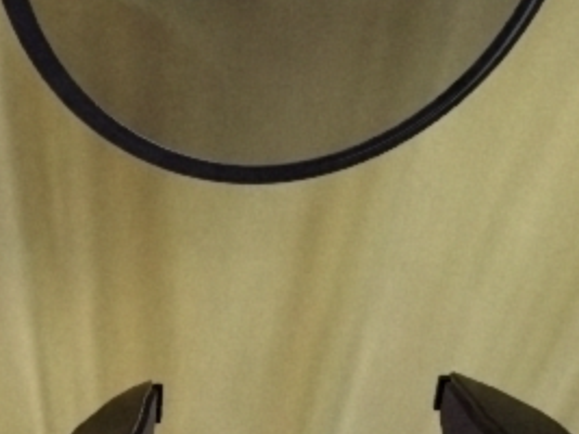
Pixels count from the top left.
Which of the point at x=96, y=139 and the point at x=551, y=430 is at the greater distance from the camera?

The point at x=96, y=139 is further away.

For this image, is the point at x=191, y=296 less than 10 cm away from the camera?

No.

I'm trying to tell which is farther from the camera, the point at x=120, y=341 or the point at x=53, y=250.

The farther one is the point at x=120, y=341.

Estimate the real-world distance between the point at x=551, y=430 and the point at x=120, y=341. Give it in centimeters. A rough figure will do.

Best guess: 23 cm.

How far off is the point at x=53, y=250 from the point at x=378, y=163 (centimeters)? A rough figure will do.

About 12 cm.

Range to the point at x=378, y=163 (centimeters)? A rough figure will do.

About 26 cm from the camera.

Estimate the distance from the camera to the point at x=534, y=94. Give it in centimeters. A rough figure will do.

Approximately 26 cm.

